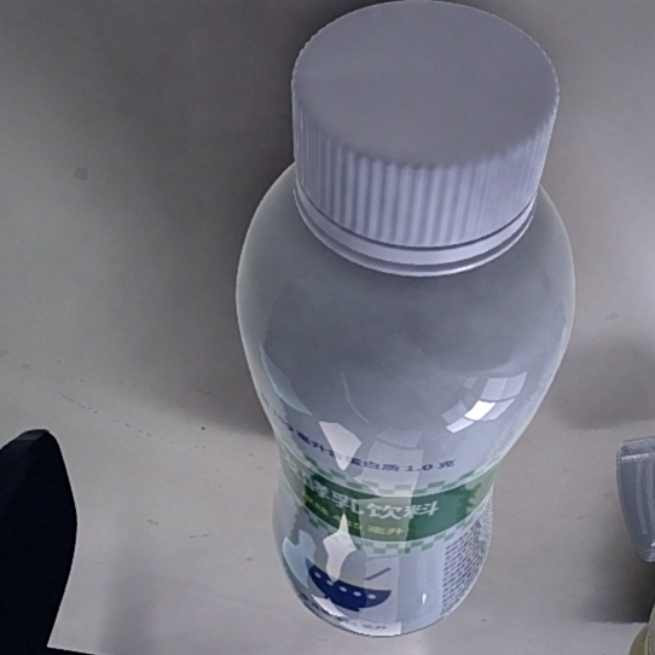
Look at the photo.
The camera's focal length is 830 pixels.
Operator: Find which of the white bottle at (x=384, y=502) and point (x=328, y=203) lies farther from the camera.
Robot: the white bottle at (x=384, y=502)
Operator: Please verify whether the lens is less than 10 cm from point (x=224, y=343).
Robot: no
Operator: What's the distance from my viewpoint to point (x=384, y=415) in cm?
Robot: 13.8 cm
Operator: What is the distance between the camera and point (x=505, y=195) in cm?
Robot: 11.8 cm
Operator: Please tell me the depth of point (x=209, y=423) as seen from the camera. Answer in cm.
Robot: 25.5 cm
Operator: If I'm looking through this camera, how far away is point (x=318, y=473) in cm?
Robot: 16.8 cm
